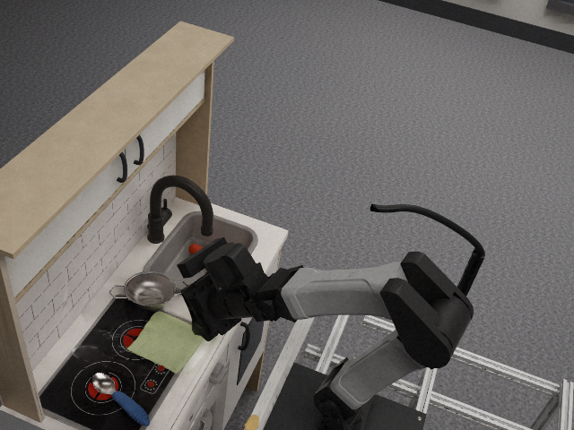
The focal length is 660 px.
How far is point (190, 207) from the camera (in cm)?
151.7
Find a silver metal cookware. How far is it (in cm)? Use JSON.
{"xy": [143, 288], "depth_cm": 131.7}
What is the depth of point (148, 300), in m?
1.30
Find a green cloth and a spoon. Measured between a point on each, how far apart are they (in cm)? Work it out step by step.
Green cloth: pixel (172, 336), depth ≈ 123.4 cm
Spoon: pixel (107, 384), depth ≈ 114.7 cm
Difference in the image plane ≈ 12.0 cm
Depth difference = 123.4 - 114.7 = 8.7 cm
Distance = √(difference in the image plane² + depth difference²) = √(12.0² + 8.7²) = 14.8 cm
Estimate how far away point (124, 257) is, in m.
1.37
